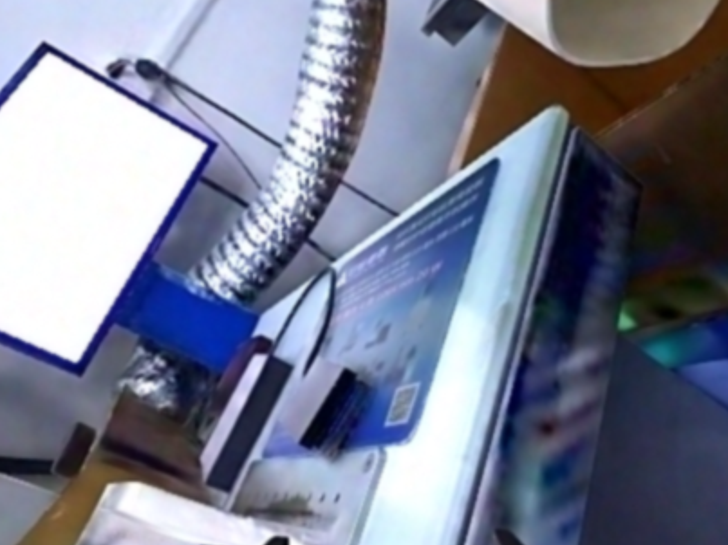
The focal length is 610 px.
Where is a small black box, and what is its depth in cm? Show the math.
Location: (311, 410)
Edge pixels: (301, 445), (347, 368)
Span in pixels = sqrt((347 - 301)^2 + (445 - 368)^2) = 90 px
Actual span ≈ 6.6 cm
Depth = focal length * actual span / span in pixels = 610 * 6.6 / 90 = 44.7 cm
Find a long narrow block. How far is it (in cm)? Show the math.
Location: (253, 392)
Edge pixels: (208, 487), (274, 355)
Span in pixels = sqrt((274 - 208)^2 + (487 - 355)^2) = 148 px
Actual span ≈ 15.6 cm
Depth = focal length * actual span / span in pixels = 610 * 15.6 / 148 = 64.3 cm
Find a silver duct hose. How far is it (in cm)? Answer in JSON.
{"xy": [280, 222], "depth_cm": 97.0}
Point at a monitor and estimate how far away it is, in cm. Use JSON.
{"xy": [80, 233], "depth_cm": 85.6}
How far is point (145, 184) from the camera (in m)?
0.92
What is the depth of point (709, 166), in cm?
53.6
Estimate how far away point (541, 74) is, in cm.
96.5
